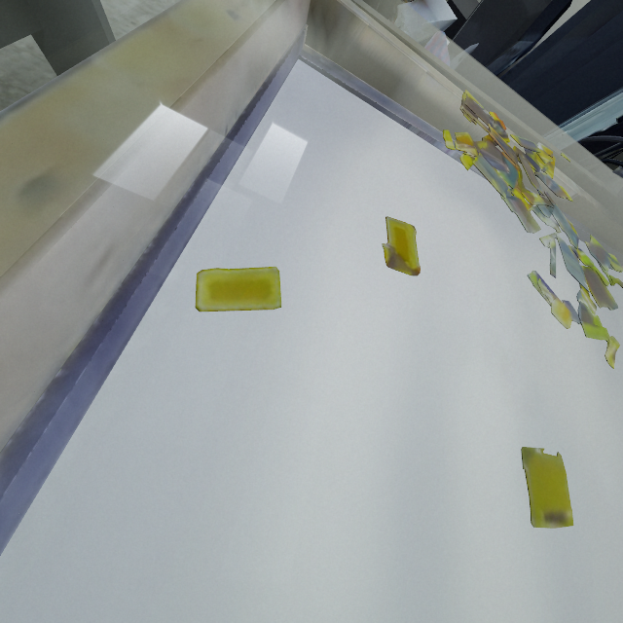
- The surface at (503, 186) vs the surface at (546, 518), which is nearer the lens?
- the surface at (546, 518)
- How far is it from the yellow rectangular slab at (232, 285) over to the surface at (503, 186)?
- around 27.9 cm
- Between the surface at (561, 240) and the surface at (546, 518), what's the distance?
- around 24.7 cm
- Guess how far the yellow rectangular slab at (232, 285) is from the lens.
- around 9.3 cm
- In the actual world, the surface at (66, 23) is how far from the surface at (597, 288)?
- around 179.5 cm
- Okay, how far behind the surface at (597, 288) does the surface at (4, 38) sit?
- around 54.5 cm
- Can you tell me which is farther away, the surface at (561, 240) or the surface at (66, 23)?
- the surface at (66, 23)
